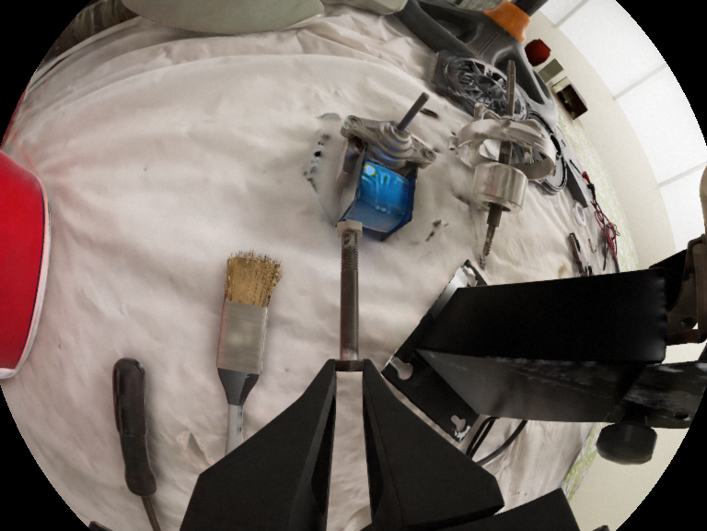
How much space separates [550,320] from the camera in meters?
0.090

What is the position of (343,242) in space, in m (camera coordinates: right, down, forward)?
(-0.004, -0.010, 0.113)

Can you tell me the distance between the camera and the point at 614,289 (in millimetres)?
69

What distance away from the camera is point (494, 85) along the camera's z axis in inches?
9.40

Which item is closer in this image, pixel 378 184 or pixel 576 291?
pixel 576 291

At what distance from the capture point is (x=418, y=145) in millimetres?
153

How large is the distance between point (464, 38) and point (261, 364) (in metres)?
0.553

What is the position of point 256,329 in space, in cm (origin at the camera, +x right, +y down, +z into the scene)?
(-4.9, 3.2, 12.2)

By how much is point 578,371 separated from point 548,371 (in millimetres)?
15

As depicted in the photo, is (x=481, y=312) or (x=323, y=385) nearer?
(x=323, y=385)

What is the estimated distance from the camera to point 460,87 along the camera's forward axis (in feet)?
0.738

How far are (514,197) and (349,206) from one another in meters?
0.124

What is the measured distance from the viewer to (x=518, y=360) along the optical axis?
0.090 meters

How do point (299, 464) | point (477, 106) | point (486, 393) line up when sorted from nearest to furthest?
point (299, 464)
point (486, 393)
point (477, 106)

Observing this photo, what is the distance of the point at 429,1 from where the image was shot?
27.4 cm

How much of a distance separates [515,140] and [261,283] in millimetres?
180

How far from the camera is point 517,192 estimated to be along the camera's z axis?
15.7 centimetres
